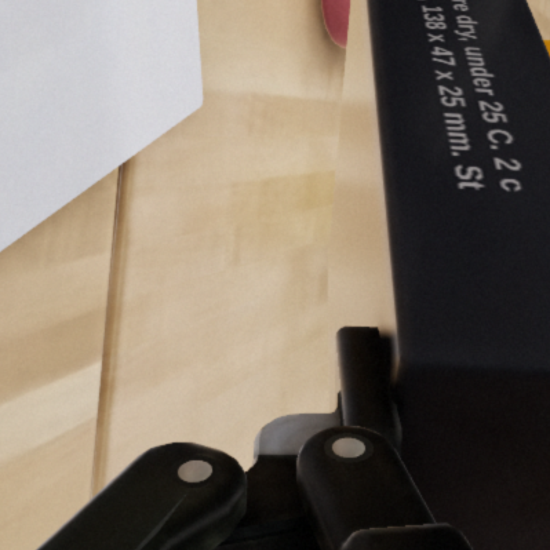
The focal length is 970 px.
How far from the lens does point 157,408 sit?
1.715ft

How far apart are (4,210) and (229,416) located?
0.955 ft

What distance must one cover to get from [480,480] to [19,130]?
262 mm

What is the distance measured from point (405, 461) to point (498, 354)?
0.075ft

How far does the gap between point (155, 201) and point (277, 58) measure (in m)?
0.160

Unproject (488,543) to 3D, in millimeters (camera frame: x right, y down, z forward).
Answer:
(33, 41, 154)

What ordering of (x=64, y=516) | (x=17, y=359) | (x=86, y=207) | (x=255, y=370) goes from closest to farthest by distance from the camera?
1. (x=17, y=359)
2. (x=86, y=207)
3. (x=64, y=516)
4. (x=255, y=370)

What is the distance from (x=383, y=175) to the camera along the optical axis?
0.163 m

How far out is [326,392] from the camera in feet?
2.639

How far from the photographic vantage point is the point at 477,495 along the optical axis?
0.147m

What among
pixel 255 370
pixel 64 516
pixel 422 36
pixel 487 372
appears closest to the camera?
pixel 487 372

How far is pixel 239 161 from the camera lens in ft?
1.846

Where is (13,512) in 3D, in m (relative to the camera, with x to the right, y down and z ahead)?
(-0.109, 0.098, 0.414)

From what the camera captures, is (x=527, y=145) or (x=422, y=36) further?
(x=422, y=36)

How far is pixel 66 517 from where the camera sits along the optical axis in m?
0.456

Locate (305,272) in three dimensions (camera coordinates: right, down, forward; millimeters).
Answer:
(22, -2, 706)

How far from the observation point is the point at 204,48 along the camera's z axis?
0.497 meters

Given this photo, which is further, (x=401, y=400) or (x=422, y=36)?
(x=422, y=36)

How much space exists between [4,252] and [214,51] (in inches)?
7.37

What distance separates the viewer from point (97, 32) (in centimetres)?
39.3

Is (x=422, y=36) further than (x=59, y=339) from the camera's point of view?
No

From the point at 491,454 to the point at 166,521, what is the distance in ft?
0.180

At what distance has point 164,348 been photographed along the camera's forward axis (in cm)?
51.7
